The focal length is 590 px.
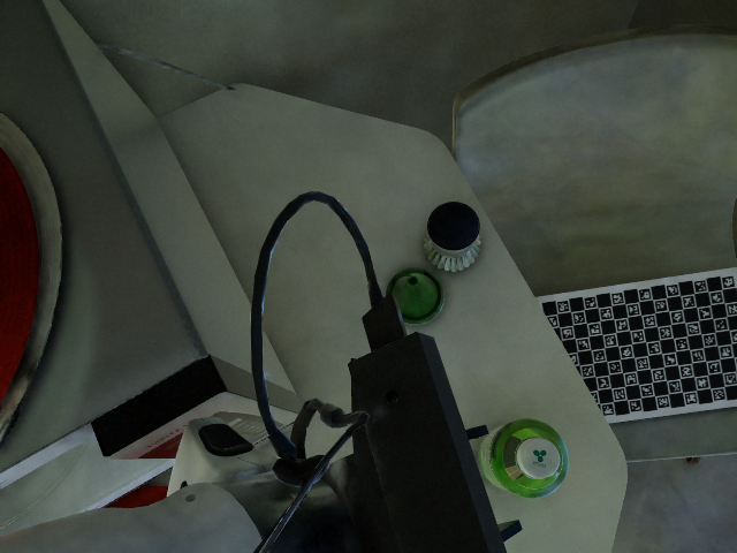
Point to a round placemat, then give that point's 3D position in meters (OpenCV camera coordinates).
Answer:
(48,280), at (-0.230, 0.003, 0.426)

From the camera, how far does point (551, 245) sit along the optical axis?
0.968 metres

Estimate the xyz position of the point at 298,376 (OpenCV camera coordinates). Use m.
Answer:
(-0.083, 0.118, 0.701)

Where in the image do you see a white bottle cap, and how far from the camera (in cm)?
(531, 459), 45.3 cm

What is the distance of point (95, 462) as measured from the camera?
64.5cm

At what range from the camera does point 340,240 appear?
74.6cm

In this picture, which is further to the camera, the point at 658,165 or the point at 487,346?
the point at 658,165

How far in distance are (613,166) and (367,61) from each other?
401mm

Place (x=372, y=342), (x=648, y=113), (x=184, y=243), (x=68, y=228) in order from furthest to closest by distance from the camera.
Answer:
(x=648, y=113) > (x=184, y=243) > (x=68, y=228) > (x=372, y=342)

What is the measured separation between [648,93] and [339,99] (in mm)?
465

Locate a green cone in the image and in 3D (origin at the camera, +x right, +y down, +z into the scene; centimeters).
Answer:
(419, 309), at (5.9, 3.8, 68.4)

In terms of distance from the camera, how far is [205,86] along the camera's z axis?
81.5cm

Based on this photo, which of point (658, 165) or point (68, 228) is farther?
point (658, 165)

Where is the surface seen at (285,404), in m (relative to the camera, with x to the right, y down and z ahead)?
(-0.080, 0.124, 0.569)

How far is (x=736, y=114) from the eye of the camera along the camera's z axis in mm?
768

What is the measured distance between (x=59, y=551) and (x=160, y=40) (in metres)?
0.664

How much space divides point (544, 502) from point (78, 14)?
726 mm

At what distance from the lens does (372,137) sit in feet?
2.572

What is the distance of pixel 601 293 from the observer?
87.7cm

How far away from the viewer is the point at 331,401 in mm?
689
